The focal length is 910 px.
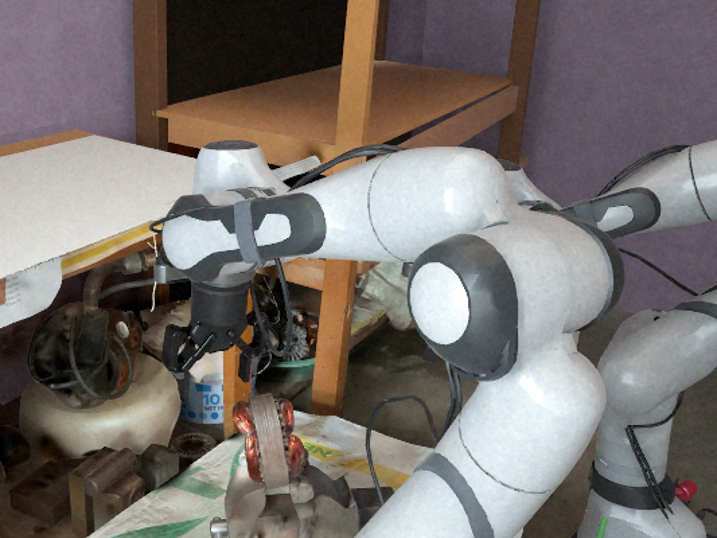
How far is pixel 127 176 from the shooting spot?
177.9 centimetres

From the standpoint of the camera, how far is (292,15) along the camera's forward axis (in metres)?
2.673

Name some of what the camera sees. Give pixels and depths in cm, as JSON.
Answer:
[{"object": "dark brown block", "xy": [46, 494], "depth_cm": 173.7}, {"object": "motor stator", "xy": [272, 467], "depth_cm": 139.2}]

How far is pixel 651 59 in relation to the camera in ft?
10.332

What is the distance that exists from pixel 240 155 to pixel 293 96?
1406mm

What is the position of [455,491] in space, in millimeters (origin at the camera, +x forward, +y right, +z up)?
(820, 87, -200)

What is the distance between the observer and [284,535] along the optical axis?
1488 mm

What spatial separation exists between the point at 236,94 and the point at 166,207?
88.3 cm

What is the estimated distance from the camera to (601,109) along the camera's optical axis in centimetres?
328.6

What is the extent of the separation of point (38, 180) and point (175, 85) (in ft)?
2.081

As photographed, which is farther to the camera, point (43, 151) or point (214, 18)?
point (214, 18)

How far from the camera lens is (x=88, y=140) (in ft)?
6.624

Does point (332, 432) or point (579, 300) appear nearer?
point (579, 300)

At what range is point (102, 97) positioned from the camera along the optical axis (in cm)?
216.1

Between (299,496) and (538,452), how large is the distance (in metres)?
0.757

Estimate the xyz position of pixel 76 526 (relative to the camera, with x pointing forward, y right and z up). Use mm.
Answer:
(1689, -524, -478)

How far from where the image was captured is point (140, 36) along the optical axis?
7.015ft

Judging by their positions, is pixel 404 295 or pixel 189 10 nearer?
pixel 189 10
